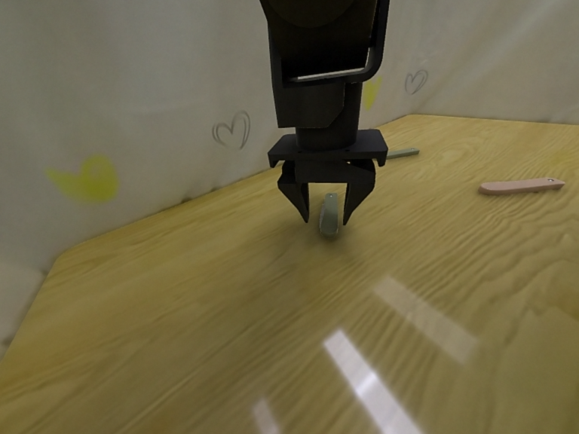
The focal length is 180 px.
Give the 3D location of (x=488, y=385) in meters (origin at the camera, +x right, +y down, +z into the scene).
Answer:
(0.131, 0.112, 0.121)

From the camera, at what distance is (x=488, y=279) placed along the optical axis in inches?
6.86

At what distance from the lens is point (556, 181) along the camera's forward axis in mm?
256

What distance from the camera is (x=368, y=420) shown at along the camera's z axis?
0.380 ft

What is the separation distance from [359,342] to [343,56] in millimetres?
212

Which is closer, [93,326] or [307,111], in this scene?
[307,111]

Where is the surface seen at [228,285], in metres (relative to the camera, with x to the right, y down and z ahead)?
(-0.068, 0.077, 0.206)

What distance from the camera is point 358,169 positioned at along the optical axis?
156 mm

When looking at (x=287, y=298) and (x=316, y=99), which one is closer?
(x=316, y=99)

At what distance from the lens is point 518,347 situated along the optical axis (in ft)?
0.439

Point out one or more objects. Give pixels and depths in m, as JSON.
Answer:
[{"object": "pink folding knife", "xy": [513, 185], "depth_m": 0.262}]

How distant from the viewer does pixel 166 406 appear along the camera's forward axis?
0.133m

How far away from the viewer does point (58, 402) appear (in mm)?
143

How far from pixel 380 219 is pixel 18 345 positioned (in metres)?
0.425

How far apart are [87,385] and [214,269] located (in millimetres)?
128

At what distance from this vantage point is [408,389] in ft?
0.408

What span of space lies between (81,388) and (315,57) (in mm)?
311

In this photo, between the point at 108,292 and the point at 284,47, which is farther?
the point at 108,292
